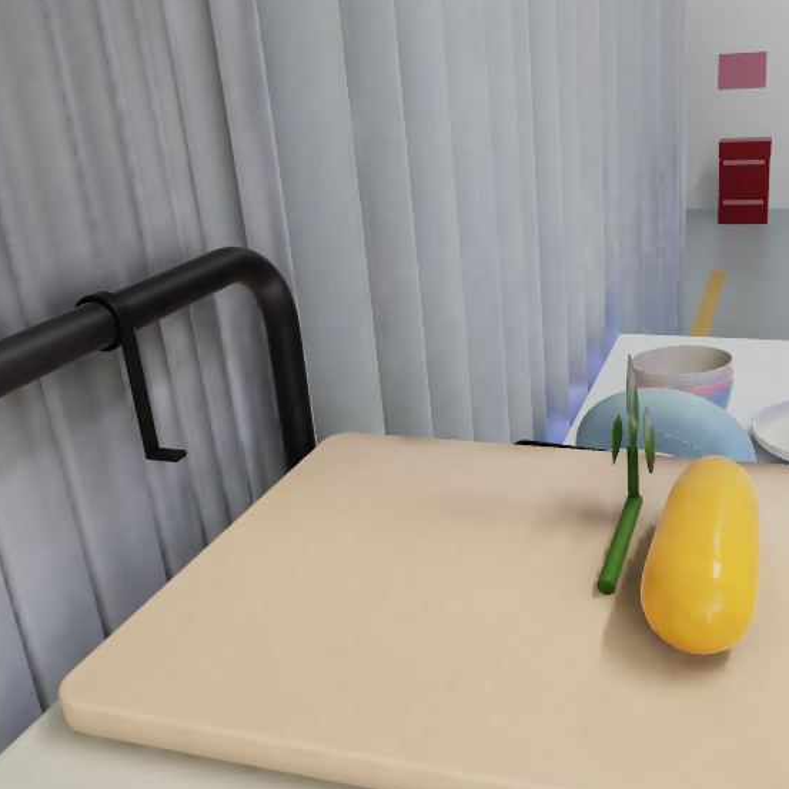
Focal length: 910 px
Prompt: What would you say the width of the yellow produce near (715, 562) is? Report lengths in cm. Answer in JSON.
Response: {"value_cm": 4.1}

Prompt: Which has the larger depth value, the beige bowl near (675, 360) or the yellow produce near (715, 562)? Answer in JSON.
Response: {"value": "beige bowl"}

